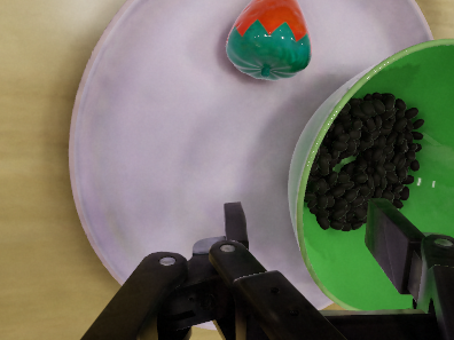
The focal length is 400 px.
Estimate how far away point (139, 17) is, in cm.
20.8
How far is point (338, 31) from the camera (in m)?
0.252
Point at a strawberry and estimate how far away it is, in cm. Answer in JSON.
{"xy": [266, 50], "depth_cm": 19.8}
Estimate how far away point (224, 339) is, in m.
0.120
